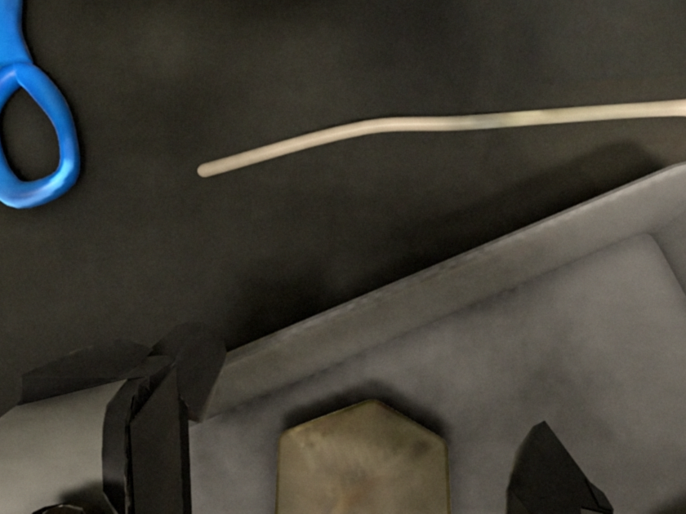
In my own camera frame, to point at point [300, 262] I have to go up.
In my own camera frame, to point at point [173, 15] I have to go up.
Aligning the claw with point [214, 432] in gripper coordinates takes 3.6 cm left and 1.8 cm down.
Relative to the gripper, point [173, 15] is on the left.
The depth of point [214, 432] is 18.7 cm.
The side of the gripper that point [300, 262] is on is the left.
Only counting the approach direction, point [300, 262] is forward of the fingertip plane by 6.9 cm.
